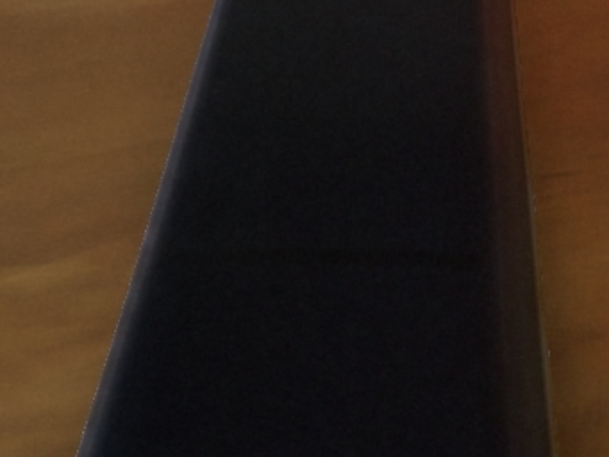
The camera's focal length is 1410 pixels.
[INFO] farther item, the surface at 206,370 vs the surface at 499,120: The surface at 499,120.
[INFO] the surface at 433,279 observed depth: 13.9 centimeters.
[INFO] the surface at 345,6 distance from lens: 19.1 centimeters.
[INFO] camera depth of the surface at 283,249: 14.4 centimeters.
[INFO] lens-to-surface at 358,175 distance: 15.5 centimeters.
